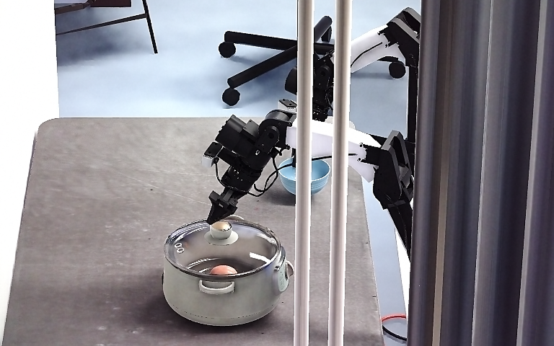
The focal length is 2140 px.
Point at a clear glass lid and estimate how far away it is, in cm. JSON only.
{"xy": [208, 259], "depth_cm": 430.1}
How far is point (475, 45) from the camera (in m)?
2.88
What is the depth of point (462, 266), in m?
3.05
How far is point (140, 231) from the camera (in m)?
4.72
